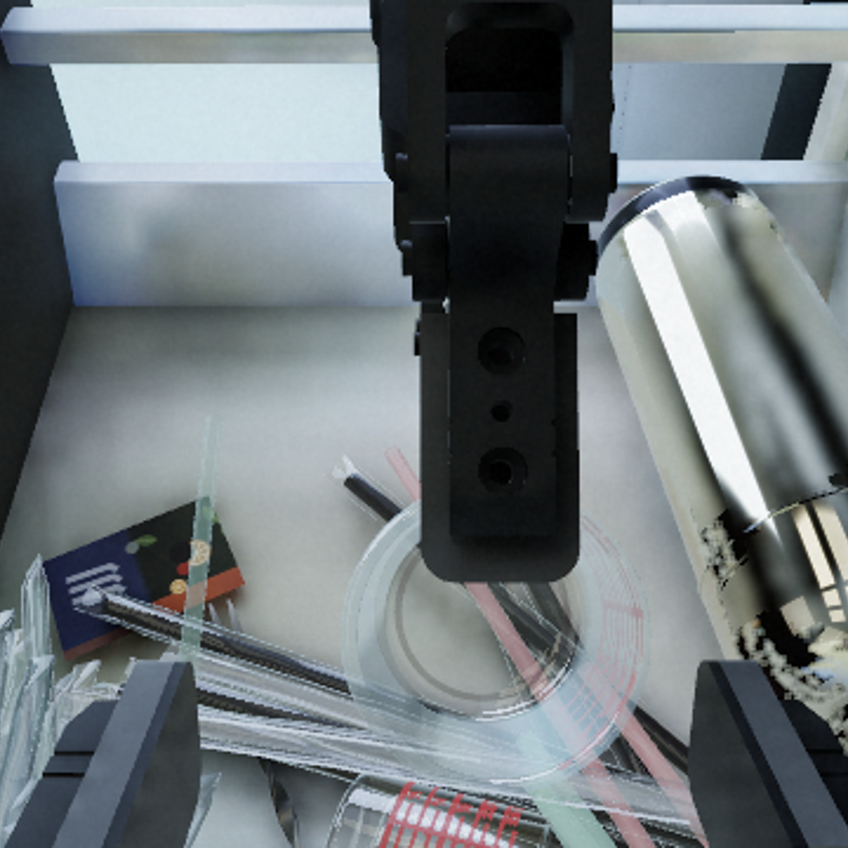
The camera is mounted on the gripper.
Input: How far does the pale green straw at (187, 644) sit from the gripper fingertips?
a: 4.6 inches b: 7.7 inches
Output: b
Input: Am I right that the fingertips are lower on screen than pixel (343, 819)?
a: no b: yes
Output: a
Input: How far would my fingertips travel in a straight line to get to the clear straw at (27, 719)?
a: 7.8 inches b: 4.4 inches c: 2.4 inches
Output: a
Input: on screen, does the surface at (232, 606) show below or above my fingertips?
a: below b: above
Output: b
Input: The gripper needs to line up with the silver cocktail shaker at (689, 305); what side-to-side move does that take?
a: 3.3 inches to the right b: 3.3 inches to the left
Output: a
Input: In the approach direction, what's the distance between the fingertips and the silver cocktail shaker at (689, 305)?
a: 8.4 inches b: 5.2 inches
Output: a
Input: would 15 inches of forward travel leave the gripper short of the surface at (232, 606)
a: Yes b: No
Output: b
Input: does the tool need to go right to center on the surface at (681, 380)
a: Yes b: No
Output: a
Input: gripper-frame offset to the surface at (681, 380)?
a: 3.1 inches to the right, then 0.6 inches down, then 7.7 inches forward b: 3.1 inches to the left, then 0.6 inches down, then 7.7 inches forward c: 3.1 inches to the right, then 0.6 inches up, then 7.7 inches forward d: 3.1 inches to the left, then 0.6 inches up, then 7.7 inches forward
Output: a
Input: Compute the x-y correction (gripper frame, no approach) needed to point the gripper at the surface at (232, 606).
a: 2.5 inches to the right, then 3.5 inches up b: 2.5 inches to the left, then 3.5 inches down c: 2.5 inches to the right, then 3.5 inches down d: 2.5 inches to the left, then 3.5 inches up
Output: b
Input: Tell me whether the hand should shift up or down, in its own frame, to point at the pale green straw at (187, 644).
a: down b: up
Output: a
